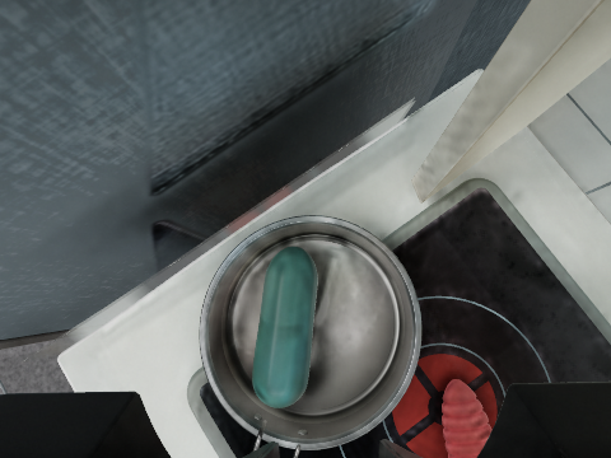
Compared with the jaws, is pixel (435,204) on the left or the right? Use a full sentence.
Compared with the jaws, pixel (435,204) is off to the right.
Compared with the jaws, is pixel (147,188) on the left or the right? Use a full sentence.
Compared with the jaws, pixel (147,188) is off to the left.
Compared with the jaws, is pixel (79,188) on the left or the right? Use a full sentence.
Compared with the jaws, pixel (79,188) is off to the left.
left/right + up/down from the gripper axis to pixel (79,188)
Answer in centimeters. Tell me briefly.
Shift 14.6 cm left and 7.3 cm up.
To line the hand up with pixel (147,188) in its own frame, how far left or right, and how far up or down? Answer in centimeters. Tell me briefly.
Move 12.8 cm left and 6.1 cm up.
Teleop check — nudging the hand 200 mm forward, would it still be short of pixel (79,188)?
no
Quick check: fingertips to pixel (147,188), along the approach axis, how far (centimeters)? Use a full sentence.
The gripper's remaining advance to be level with pixel (147,188) is 15.9 cm.
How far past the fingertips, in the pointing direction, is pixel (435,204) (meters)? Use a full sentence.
In the pointing direction, the distance still to close between the jaws and pixel (435,204) is 0.087 m.
